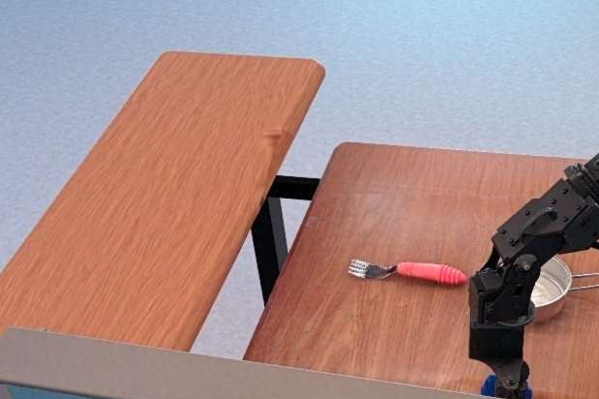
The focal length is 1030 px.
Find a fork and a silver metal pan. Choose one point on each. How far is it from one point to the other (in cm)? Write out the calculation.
Fork: at (451, 274), depth ≈ 114.6 cm
Silver metal pan: at (549, 279), depth ≈ 114.7 cm
Offset across the image ≈ 11.0 cm
Depth offset = 114.7 − 114.6 = 0.1 cm
Distance = √(offset across the image² + depth offset²) = √(11.0² + 0.1²) = 11.0 cm
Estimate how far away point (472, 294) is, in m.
0.87
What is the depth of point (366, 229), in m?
1.24
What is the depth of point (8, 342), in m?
0.80
